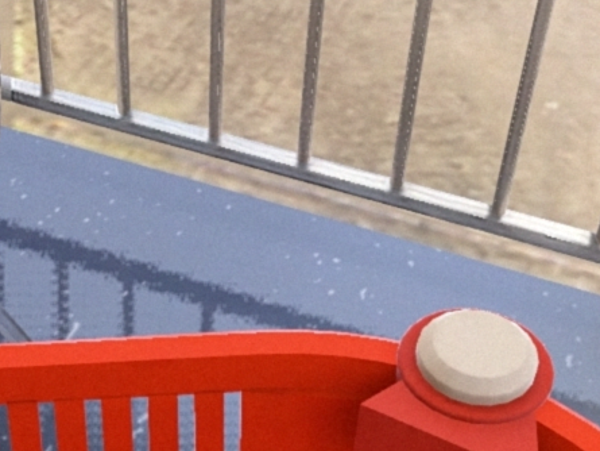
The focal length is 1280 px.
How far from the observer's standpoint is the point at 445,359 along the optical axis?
0.195 m

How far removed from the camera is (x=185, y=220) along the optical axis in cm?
163.7

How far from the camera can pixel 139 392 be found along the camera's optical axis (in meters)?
0.201

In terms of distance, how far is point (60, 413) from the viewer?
0.655 feet

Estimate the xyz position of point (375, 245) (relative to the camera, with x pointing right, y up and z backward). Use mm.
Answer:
(92, -25, -1627)

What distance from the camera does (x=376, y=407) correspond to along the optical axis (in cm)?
19.4

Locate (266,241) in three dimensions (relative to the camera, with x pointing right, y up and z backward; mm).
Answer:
(-43, -20, -1618)

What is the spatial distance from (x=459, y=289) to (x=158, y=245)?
14.49 inches

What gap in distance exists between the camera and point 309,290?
1553mm

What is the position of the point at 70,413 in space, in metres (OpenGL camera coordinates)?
(-0.036, -0.030, -0.200)

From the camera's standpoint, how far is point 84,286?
1.529m

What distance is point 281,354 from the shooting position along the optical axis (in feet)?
0.659

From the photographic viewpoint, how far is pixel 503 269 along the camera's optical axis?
1609mm
